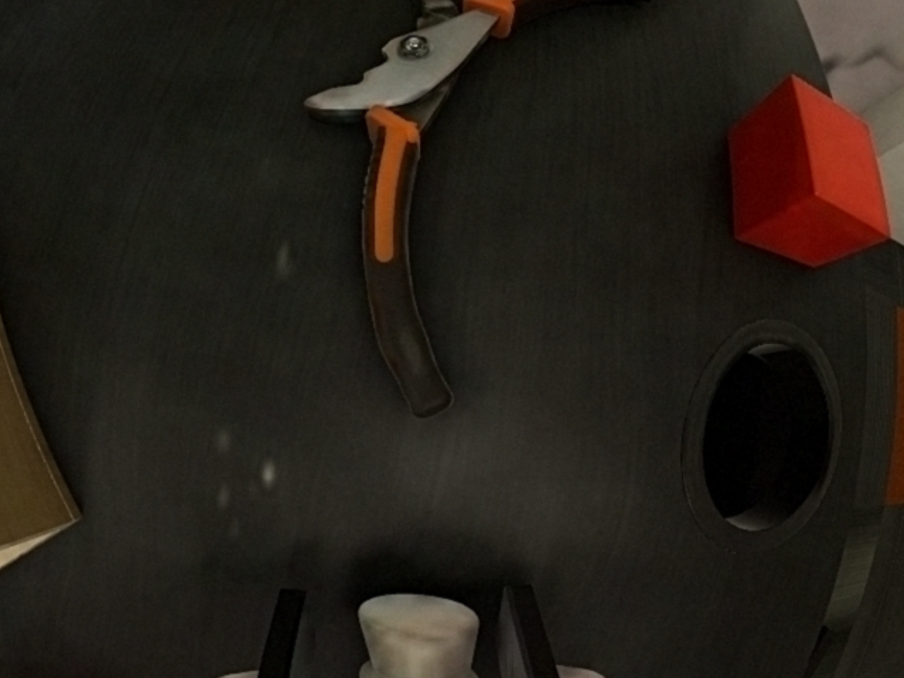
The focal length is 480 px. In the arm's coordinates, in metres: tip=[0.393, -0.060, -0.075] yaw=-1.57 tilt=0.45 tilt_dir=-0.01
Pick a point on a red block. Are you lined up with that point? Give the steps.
Red block: pixel (826, 201)
Spot straight below the gripper: (404, 584)
Error right in the image ≈ 0.123 m
Error up in the image ≈ 0.104 m
Image right, in the arm's axes = (cos(yaw), sin(yaw)) = (cos(-1.57), sin(-1.57)) = (0.001, -1.000)
Image up, in the arm's axes = (-sin(yaw), cos(yaw)) = (1.000, 0.001)
Move = error right × image right + error up × image up = 0.123 × (0.001, -1.000) + 0.104 × (1.000, 0.001) = (0.104, -0.123) m
Goal = tip + move = (0.393, -0.060) + (0.104, -0.123) = (0.497, -0.183) m
Distance to move = √(0.104² + (-0.123)²) = 0.161 m
Lined up (within 0.02 m)? 0.161 ≥ 0.02, so no
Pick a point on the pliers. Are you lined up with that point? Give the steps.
Pliers: pixel (419, 64)
Spot straight below the gripper: (404, 584)
Error right in the image ≈ 0.005 m
Error up in the image ≈ 0.158 m
Image right, in the arm's axes = (cos(yaw), sin(yaw)) = (cos(-1.57), sin(-1.57)) = (0.001, -1.000)
Image up, in the arm's axes = (-sin(yaw), cos(yaw)) = (1.000, 0.001)
Move = error right × image right + error up × image up = 0.005 × (0.001, -1.000) + 0.158 × (1.000, 0.001) = (0.158, -0.005) m
Goal = tip + move = (0.393, -0.060) + (0.158, -0.005) = (0.551, -0.065) m
Distance to move = √(0.158² + (-0.005)²) = 0.158 m
Lined up (within 0.02 m)? 0.158 ≥ 0.02, so no
